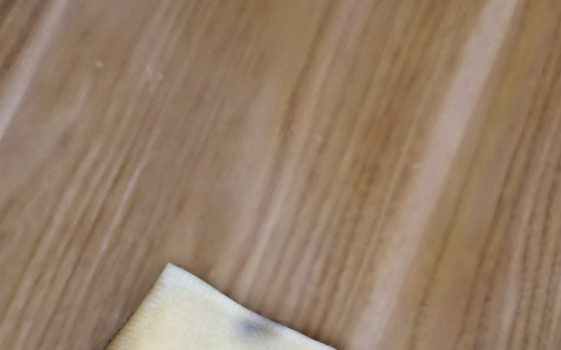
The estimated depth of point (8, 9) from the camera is 40.0 inches.
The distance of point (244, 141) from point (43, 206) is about 3.4 inches.
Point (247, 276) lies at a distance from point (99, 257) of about 2.4 inches.
